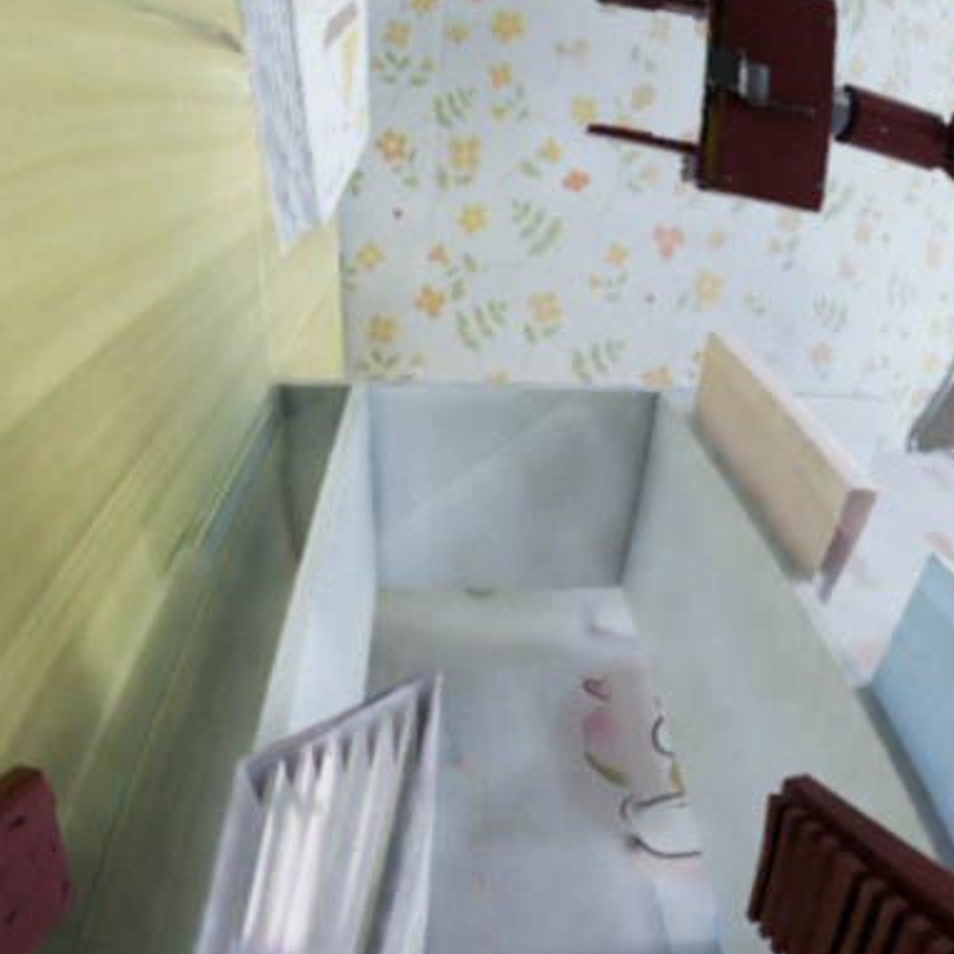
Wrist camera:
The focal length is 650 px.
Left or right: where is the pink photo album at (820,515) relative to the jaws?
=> Right.
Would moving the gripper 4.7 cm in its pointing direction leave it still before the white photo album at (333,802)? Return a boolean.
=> True
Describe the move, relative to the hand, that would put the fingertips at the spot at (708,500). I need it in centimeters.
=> Right 13.5 cm, up 3.6 cm, forward 22.3 cm.
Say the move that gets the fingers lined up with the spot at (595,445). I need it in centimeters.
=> Right 10.1 cm, up 6.6 cm.
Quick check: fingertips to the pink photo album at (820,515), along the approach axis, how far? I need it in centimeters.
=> 13.8 cm.
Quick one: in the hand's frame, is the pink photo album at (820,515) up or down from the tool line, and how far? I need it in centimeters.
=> Up 3.4 cm.
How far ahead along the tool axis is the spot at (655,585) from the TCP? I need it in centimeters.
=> 29.6 cm.
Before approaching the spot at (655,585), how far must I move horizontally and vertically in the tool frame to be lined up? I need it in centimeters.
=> Right 13.5 cm, down 1.7 cm.
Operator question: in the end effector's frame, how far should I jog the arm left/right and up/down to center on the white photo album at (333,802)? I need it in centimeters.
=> Left 1.8 cm, down 2.1 cm.
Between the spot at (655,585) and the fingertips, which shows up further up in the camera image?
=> The spot at (655,585).
